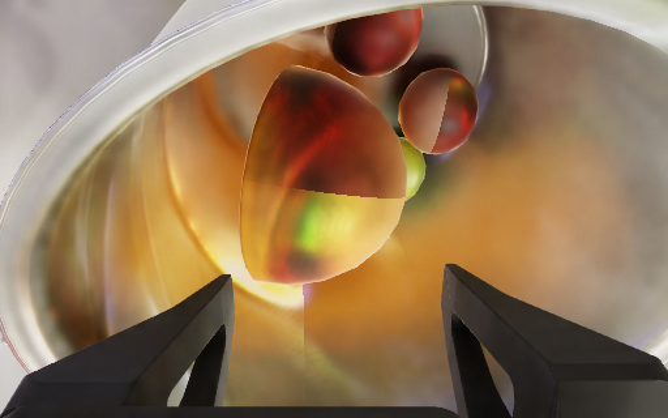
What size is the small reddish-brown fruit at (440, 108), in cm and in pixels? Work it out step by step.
Real size ≈ 2.9 cm
Endpoints: (408, 142), (469, 80)
Size in the image = √((469 - 408)² + (142 - 80)²) = 87 px
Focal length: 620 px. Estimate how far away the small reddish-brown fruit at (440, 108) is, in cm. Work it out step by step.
Distance from the camera = focal length × real size / size in the image = 620 × 2.9 / 87 = 20.7 cm
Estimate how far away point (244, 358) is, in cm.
21.1
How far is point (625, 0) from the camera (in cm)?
9.4
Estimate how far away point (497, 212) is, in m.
0.23
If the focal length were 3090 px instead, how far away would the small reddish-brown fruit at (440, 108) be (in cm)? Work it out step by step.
Distance from the camera = focal length × real size / size in the image = 3090 × 2.9 / 87 = 103.0 cm
